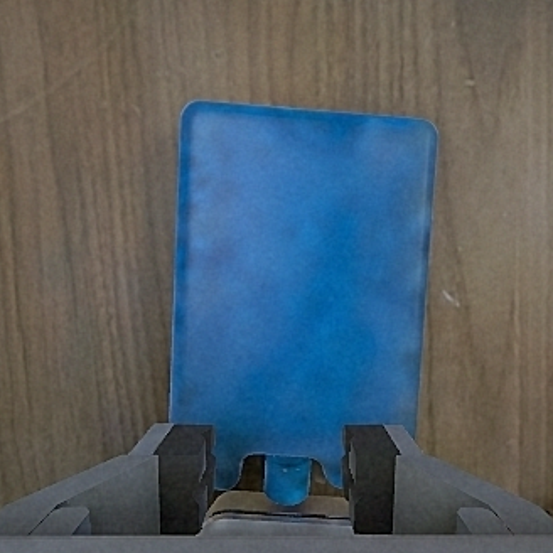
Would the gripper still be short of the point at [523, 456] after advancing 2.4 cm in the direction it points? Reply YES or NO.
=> YES
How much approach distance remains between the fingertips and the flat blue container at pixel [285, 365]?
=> 3.0 cm along the approach axis.
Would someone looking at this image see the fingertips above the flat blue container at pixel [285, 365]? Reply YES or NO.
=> NO.
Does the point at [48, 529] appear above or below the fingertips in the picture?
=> The point at [48, 529] appears below the fingertips in the picture.
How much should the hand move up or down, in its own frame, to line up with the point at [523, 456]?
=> You'd move 3.2 cm down.
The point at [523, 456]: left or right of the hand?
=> Right for the point at [523, 456].
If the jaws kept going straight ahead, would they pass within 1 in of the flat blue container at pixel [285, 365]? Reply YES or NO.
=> YES
